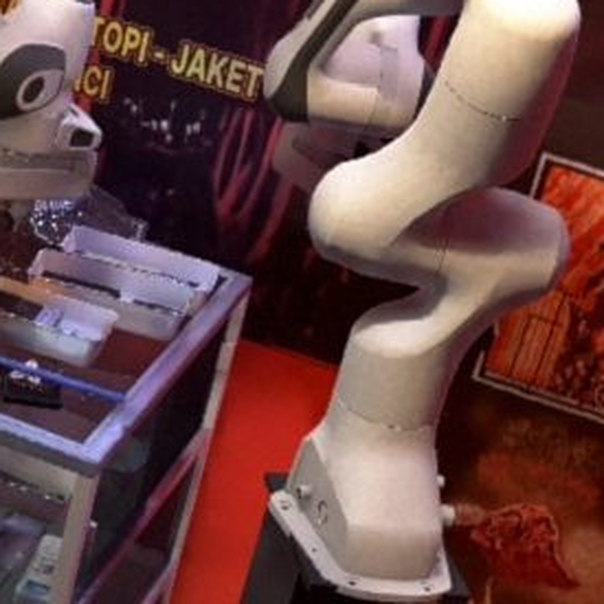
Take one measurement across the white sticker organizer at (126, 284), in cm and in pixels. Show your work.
Real size ~ 19.3 cm
Opposite edges: (28, 273), (184, 316)
Size in pixels = sqrt((184 - 28)**2 + (316 - 273)**2) = 162 px
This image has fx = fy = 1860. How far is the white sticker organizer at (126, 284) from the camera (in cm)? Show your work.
Depth = focal length * real size / size in pixels = 1860 * 19.3 / 162 = 221.6 cm
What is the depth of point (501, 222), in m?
1.77
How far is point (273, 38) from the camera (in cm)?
241.3
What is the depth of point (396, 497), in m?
1.85
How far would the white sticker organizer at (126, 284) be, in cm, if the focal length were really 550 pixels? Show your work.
Depth = focal length * real size / size in pixels = 550 * 19.3 / 162 = 65.5 cm
